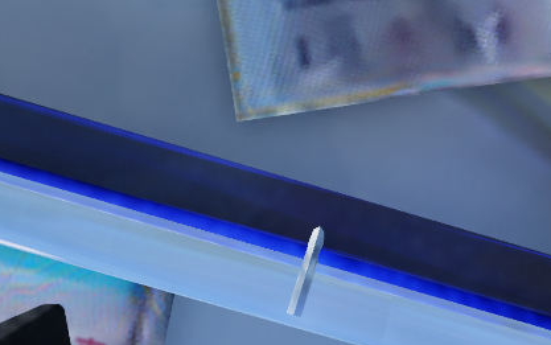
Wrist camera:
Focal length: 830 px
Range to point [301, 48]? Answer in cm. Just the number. 25
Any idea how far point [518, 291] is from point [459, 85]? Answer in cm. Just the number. 10
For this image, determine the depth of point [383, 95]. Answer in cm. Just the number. 25
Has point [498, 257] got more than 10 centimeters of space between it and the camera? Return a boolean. True
